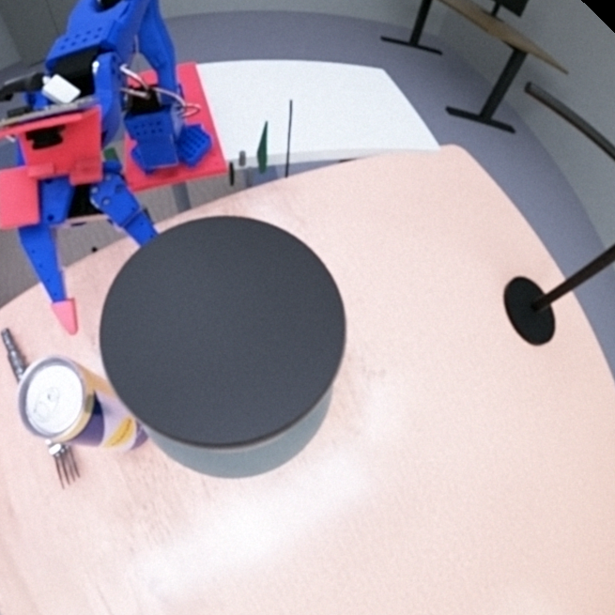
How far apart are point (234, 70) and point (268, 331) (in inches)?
26.80

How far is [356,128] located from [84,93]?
1.409 feet

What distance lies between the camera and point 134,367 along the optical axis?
0.060 m

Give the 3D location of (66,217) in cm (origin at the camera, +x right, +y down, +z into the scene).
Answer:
(-12.8, -5.6, 15.1)

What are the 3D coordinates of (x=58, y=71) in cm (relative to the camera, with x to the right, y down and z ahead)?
(-13.8, -15.6, 13.6)

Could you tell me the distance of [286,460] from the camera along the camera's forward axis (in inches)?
3.95

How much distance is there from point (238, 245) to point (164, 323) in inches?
0.95

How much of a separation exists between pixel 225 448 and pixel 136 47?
35.1 centimetres

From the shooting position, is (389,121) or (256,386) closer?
(256,386)

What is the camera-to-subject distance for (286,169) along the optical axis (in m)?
0.375

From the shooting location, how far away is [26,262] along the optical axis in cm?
110.4

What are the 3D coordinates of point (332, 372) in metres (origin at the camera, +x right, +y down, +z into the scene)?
(0.005, 0.013, 0.066)

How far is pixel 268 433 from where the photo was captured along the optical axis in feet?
0.195

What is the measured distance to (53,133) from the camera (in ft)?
0.323

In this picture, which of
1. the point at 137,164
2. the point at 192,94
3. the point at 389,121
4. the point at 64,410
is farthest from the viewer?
the point at 389,121

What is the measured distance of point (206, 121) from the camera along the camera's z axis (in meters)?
0.444

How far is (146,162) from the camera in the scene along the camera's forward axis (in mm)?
341

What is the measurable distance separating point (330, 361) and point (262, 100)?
56.7 cm

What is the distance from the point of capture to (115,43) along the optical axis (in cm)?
14.8

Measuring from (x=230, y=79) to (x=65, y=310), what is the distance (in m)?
0.559

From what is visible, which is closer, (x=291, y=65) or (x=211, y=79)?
(x=211, y=79)

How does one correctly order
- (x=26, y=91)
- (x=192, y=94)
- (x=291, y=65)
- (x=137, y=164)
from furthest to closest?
(x=291, y=65) > (x=192, y=94) > (x=137, y=164) > (x=26, y=91)

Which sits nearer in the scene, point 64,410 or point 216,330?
point 216,330
